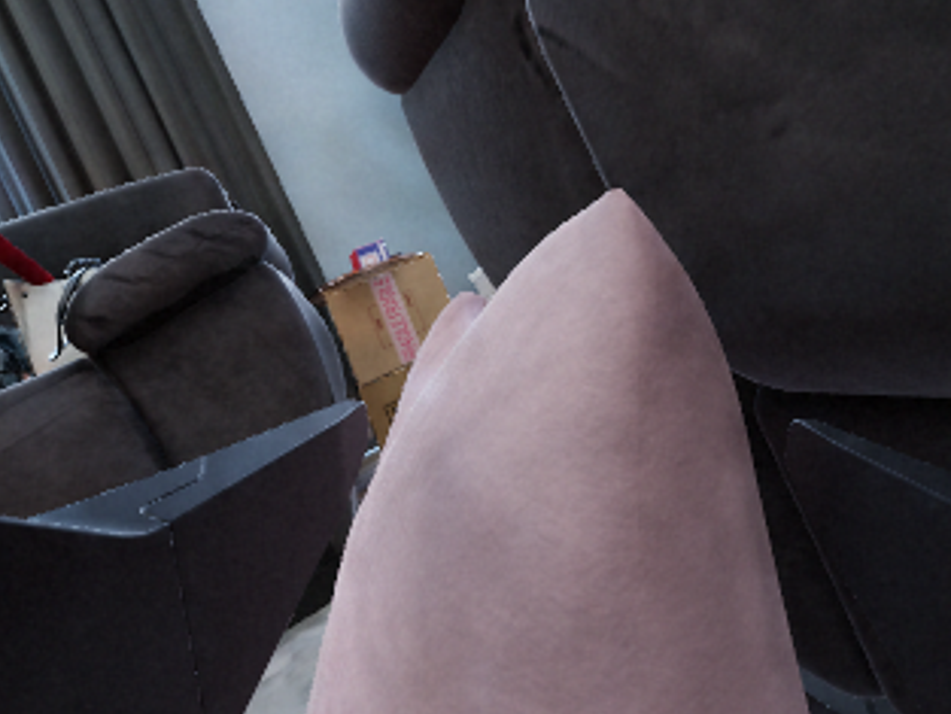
Question: My fingers vs the spot at pixel (761, 393): how far apart, left to right? (Unit: inches)
Answer: Probably 3.3 inches to the right.

Question: How far to go forward till I'm level with the spot at pixel (761, 393)? (Unit: inches)
Answer: Still 4.0 inches.

